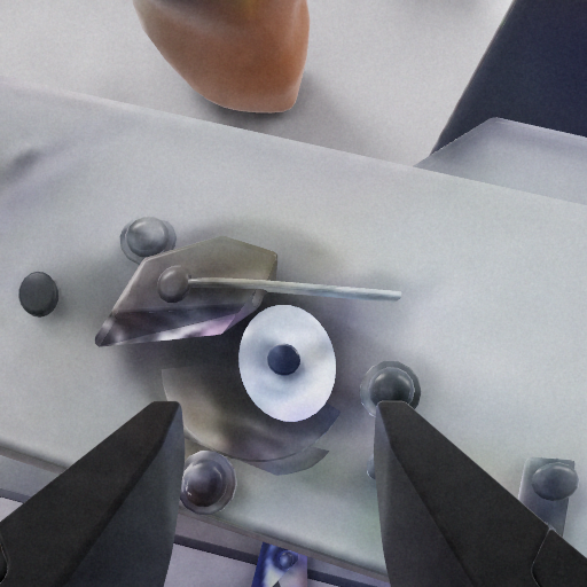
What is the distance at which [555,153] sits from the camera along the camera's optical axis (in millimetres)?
149

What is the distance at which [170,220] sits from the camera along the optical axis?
5.52 inches

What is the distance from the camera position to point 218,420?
0.135m

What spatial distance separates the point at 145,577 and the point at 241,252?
2.63 inches

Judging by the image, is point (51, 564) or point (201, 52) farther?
point (201, 52)

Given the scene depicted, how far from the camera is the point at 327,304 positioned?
137mm

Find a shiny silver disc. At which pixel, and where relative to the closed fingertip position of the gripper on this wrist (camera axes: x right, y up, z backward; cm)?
[279,404], offset (0.0, 0.1, -1.9)

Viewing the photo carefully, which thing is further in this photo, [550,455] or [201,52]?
[201,52]

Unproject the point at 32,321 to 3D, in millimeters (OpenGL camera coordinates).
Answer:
(-54, -6, -140)

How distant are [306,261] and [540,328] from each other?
0.049m

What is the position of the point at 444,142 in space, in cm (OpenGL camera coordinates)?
(3.7, 3.7, -16.3)

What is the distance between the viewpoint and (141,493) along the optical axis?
0.077 metres

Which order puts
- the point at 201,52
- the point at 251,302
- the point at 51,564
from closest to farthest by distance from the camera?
the point at 51,564
the point at 251,302
the point at 201,52

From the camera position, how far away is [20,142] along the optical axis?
0.477ft

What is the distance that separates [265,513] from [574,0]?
0.135m

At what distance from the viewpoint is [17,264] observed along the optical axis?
0.141 meters

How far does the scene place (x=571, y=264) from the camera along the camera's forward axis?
138 mm

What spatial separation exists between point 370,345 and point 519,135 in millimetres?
59
